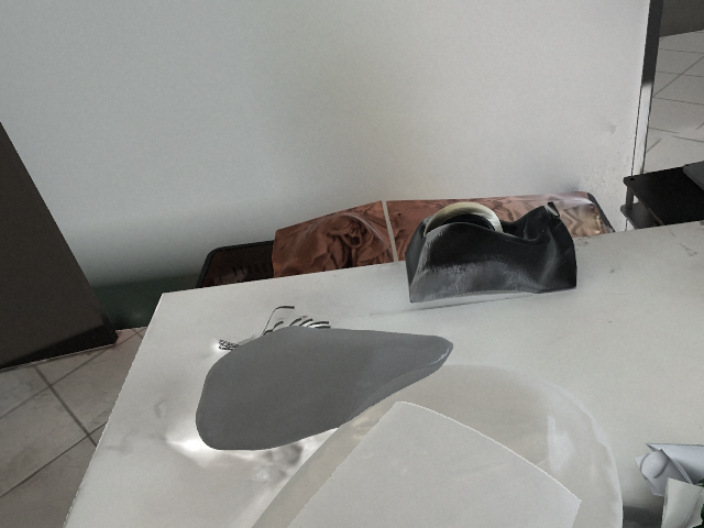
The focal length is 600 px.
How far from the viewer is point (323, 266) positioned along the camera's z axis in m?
1.520

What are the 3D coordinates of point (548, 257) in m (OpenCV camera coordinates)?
(0.227, -0.007, 0.696)

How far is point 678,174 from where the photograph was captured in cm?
158.7

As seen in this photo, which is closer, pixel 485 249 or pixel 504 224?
pixel 485 249

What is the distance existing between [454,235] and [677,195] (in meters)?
1.095

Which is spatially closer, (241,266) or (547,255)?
(547,255)

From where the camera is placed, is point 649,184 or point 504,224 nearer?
point 504,224

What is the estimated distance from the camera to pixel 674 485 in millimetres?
421

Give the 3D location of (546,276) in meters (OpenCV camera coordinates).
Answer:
(0.228, 0.015, 0.708)

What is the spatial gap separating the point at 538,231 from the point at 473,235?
0.085m

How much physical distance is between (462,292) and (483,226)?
0.269 feet

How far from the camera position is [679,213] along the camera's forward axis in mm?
1451

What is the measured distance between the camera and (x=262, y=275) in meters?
1.911

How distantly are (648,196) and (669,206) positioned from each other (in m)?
0.064

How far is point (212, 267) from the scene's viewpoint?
5.993 feet

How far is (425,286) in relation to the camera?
0.716 metres

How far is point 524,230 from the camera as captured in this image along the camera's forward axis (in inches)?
28.86

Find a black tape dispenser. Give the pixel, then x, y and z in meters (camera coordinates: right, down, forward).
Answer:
(546, 266), at (0.226, 0.003, 0.701)
